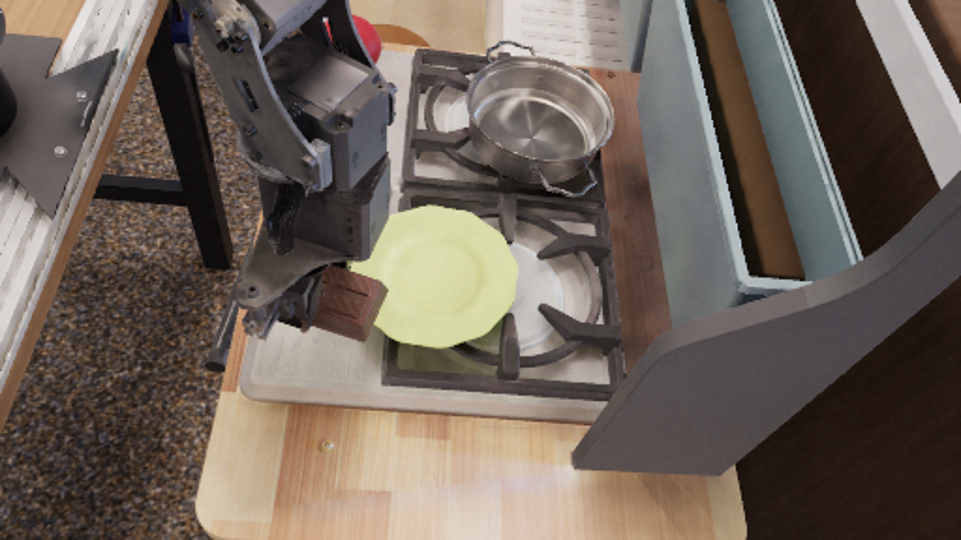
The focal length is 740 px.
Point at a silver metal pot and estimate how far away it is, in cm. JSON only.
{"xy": [545, 102], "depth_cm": 53.1}
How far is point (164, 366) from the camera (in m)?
0.971
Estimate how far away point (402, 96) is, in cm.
54.2
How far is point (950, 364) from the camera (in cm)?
43.9
